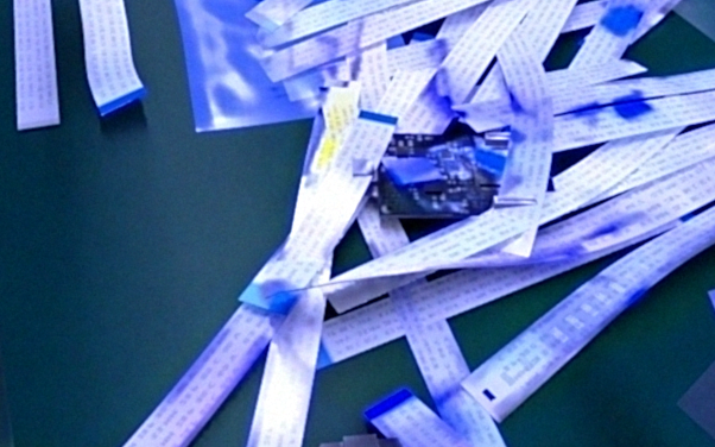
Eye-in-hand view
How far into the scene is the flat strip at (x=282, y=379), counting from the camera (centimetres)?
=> 24.5 centimetres
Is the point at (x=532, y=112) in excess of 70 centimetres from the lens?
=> no
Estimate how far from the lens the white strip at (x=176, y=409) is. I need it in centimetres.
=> 23.7 centimetres
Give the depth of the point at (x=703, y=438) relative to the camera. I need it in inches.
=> 9.4 inches
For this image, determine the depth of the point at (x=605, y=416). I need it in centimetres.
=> 24.2 centimetres
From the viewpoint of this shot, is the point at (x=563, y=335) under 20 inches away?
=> yes
